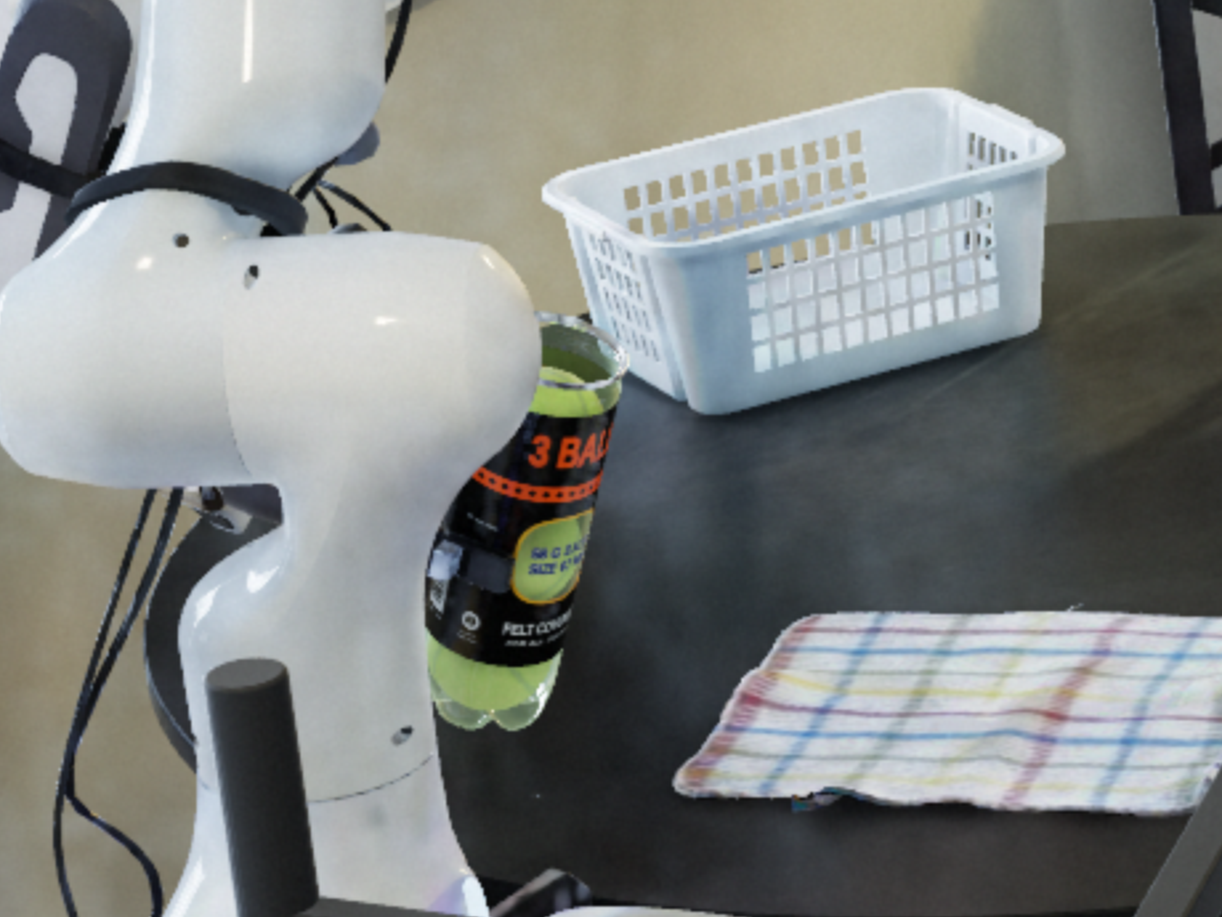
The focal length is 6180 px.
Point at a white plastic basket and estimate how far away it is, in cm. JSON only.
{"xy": [684, 341], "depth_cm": 369.4}
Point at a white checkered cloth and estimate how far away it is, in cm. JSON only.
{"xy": [864, 705], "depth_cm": 325.6}
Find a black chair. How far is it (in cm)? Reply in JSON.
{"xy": [1191, 187], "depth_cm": 437.4}
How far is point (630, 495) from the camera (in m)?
3.599
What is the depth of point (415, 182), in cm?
437.8
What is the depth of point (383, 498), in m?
2.735
